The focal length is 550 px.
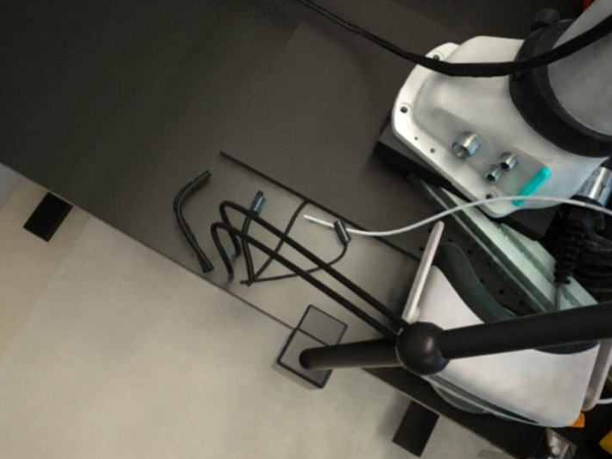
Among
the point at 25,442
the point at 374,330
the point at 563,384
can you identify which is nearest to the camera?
the point at 563,384

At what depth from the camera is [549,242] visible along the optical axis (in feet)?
2.179

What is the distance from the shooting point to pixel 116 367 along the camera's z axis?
124.6cm

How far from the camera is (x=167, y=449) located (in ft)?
3.968

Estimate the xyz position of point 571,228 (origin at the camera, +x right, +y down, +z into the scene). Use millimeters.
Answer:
(287, -1, 633)

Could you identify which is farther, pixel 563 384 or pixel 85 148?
pixel 85 148

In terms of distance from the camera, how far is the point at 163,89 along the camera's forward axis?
2.269ft

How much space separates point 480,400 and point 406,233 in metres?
0.212

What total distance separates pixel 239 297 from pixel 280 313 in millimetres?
51

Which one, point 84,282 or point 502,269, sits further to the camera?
point 84,282

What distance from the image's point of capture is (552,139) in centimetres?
52.4

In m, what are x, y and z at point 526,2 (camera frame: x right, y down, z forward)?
(0.299, -0.310, 0.798)

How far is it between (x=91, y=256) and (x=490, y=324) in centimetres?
115.4

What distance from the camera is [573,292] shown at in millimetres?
621

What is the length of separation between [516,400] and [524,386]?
0.044ft

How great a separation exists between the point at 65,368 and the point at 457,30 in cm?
106.4

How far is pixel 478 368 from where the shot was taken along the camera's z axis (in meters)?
0.487

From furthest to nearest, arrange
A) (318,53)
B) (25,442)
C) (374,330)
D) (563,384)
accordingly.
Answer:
(25,442) > (318,53) > (374,330) > (563,384)

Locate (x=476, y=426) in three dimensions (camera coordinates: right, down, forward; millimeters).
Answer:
(185, 215, 616)

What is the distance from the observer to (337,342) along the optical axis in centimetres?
61.4

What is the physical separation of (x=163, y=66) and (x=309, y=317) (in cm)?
36.9

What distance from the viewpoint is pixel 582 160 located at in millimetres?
540

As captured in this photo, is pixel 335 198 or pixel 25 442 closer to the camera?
pixel 335 198
